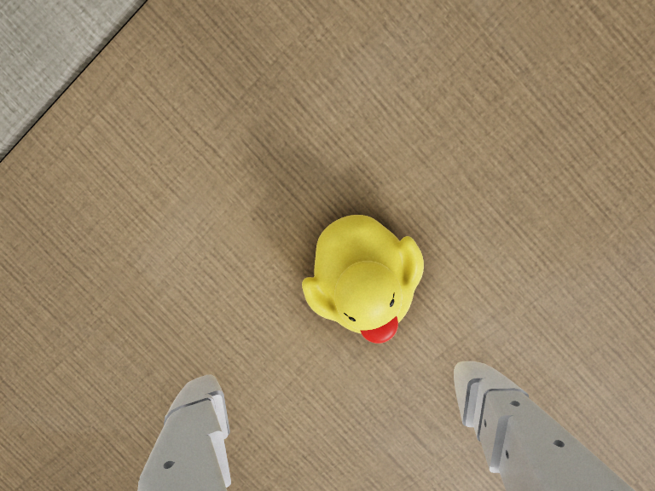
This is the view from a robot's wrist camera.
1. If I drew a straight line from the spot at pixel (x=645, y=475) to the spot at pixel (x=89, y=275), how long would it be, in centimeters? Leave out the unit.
18.3
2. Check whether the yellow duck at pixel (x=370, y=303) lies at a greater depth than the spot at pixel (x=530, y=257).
No.
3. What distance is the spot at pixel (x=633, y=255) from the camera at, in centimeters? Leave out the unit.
13.5
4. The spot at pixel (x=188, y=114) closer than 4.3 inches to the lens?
No.
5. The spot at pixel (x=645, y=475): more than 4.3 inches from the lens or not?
Yes.
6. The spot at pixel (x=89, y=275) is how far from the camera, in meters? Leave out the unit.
0.146
